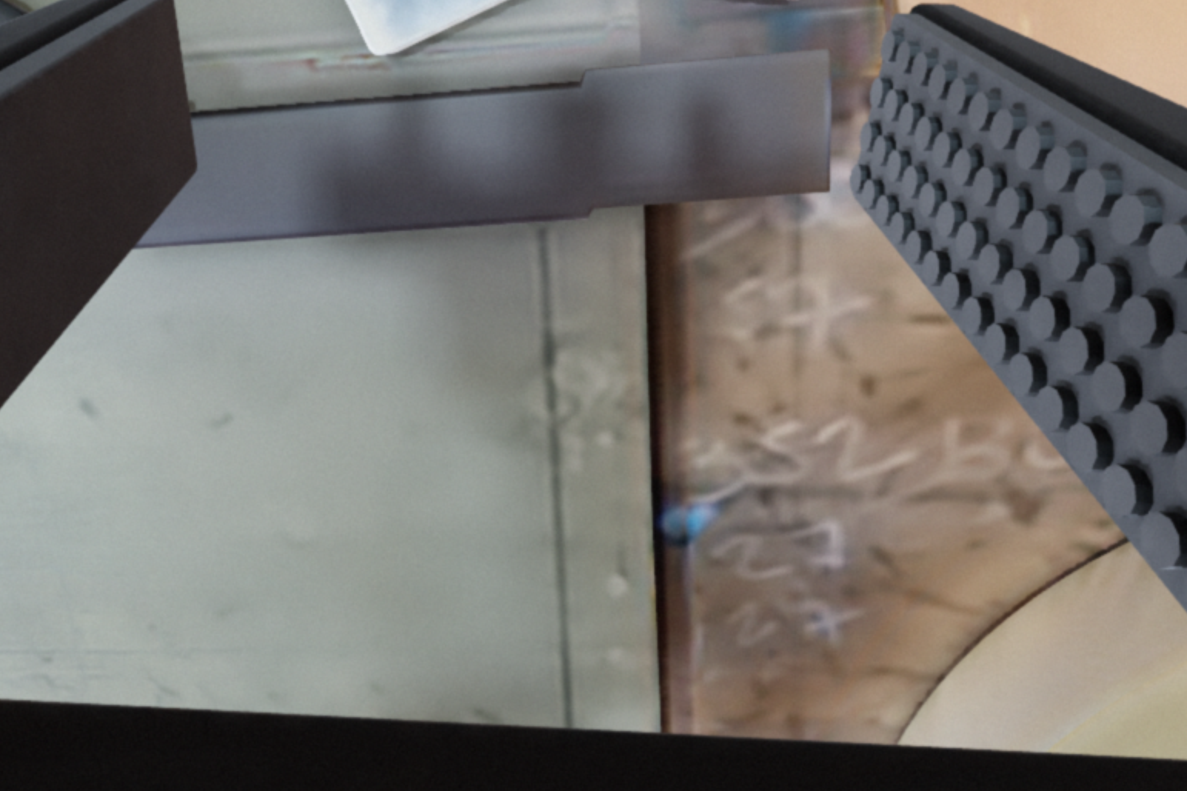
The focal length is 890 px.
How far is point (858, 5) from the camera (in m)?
0.30
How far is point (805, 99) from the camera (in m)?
0.28
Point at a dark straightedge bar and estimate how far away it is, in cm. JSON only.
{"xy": [625, 160], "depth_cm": 28.9}
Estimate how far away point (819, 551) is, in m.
0.36
